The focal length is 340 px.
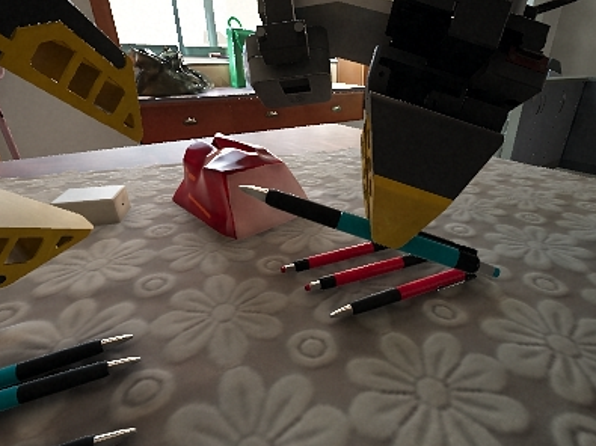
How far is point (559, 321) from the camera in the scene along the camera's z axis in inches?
8.26

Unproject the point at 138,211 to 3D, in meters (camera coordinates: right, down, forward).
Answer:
(-0.184, -0.012, 0.415)

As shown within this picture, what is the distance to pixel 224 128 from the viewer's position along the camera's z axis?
6.022 feet

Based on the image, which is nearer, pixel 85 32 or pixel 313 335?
pixel 85 32

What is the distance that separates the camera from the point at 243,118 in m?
1.871

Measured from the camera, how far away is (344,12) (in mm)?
158

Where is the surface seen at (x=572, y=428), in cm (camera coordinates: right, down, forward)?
(13.4, 10.0, 14.6)

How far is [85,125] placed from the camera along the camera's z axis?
60.31 inches

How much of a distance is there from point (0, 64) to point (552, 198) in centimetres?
51.7

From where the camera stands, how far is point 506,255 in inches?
11.37

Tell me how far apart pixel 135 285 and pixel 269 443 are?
0.176 metres

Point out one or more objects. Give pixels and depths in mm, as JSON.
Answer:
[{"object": "teal click pen", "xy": [414, 247], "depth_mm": 164}]

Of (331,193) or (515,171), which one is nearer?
(331,193)

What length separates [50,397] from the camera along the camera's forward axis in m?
0.187

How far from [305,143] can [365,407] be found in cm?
63.3

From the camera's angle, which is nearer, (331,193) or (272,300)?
(272,300)

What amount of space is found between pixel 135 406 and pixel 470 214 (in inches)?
14.13

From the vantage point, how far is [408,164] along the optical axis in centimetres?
14.0
